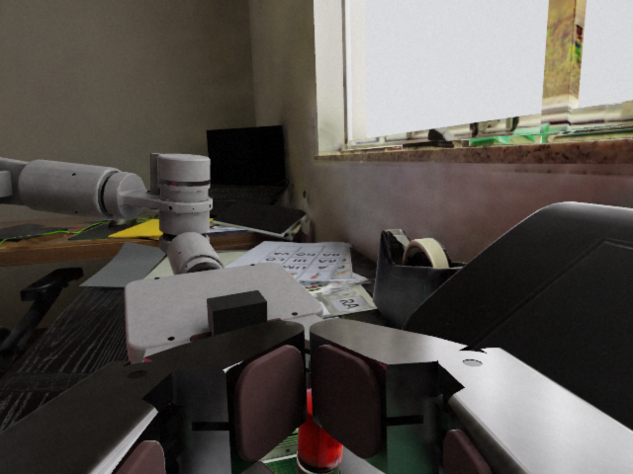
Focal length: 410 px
<question>Tell me the distance from the viewpoint to the office chair at (46,286).</question>
<answer>about 109 centimetres</answer>
<question>Give me the depth of the black notebook at (259,218).</question>
<answer>about 127 centimetres</answer>
<question>Distance from camera: which is greater, the yellow folder at (149,227) or point (228,283)?</question>
<answer>the yellow folder at (149,227)</answer>
<question>What's the camera depth reading for point (245,281)?</question>
<answer>about 39 centimetres</answer>
<question>Say which is more distant from the camera: point (233,460) or point (140,349).</question>
<answer>point (140,349)</answer>
<question>Need to know the nearer one: point (252,139) or point (272,348).</question>
<answer>point (272,348)</answer>
<question>From the black notebook at (259,218), how far is the yellow folder at (149,227)?</question>
<answer>about 35 centimetres</answer>
